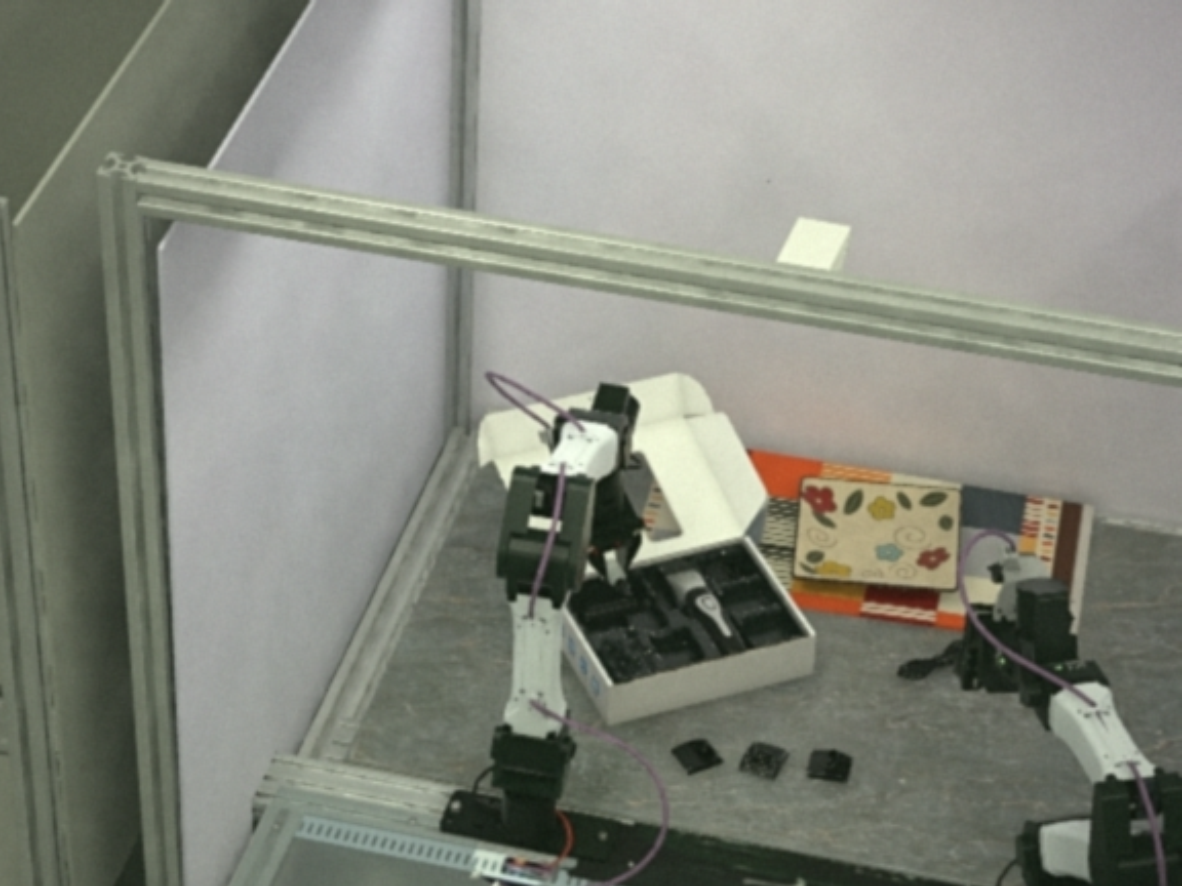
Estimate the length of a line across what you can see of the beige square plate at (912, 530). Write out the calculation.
Actual size: about 20.6 cm
Edge pixels: (796, 527), (959, 541)
Size in pixels = sqrt((959 - 796)^2 + (541 - 527)^2) = 164 px
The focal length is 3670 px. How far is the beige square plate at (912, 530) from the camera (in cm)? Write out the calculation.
Distance = focal length * actual size / size in pixels = 3670 * 20.6 / 164 = 461.0 cm
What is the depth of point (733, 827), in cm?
423.6
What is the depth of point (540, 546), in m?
4.002
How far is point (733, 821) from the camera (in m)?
4.244
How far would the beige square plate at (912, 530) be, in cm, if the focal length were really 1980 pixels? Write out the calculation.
Distance = focal length * actual size / size in pixels = 1980 * 20.6 / 164 = 248.7 cm
